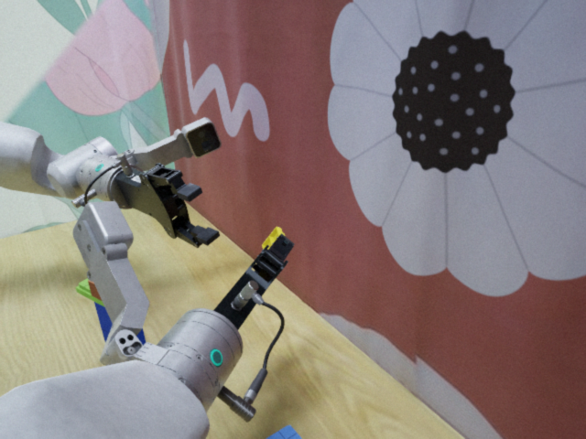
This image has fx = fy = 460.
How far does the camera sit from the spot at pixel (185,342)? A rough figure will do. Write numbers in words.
thirty-two centimetres

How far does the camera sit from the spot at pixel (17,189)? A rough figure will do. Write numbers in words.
sixty-four centimetres

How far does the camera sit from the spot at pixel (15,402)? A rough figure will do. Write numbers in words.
sixteen centimetres

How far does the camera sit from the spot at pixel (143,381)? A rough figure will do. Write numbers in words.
twenty-four centimetres

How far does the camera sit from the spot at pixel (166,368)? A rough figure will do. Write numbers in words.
twenty-nine centimetres

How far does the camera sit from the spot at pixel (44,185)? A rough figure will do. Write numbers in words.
sixty-five centimetres

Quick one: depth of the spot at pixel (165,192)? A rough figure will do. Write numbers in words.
fifty-one centimetres

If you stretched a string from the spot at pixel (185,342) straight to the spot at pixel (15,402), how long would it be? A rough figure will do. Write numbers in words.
sixteen centimetres

